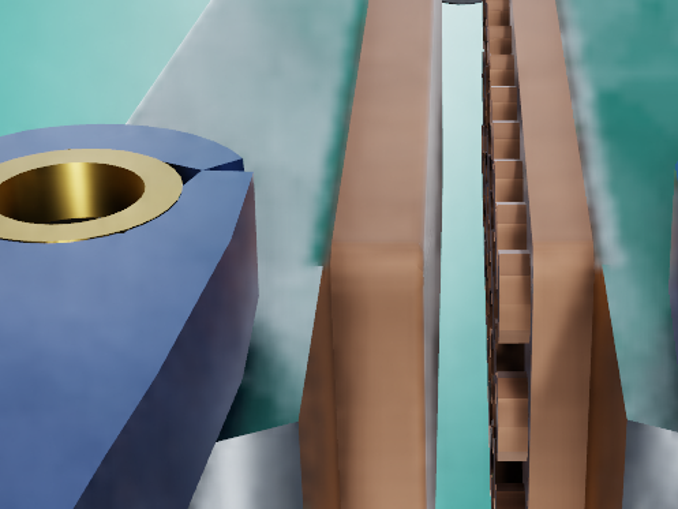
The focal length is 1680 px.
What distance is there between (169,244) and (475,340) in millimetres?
212

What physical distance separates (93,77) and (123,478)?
0.205m

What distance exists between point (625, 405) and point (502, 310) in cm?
1.3

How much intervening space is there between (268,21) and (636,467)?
0.114ft

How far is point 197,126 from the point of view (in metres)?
0.062

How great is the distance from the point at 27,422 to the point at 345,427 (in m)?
0.023

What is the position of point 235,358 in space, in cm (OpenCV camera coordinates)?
(-0.3, 0.3, 4.3)

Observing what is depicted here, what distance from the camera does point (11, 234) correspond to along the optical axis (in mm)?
43

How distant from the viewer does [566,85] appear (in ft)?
0.219

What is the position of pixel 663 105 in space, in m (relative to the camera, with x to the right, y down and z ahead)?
(0.012, -0.006, 0.062)

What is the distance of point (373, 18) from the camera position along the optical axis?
0.075 metres

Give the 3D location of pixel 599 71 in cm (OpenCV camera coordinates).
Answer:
(1.0, -0.7, 6.6)

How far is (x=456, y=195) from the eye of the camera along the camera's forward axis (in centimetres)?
24.1

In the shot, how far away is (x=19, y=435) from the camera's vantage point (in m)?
0.034

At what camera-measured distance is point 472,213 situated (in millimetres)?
242

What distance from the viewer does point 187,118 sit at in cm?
6.2

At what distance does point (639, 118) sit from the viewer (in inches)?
2.41
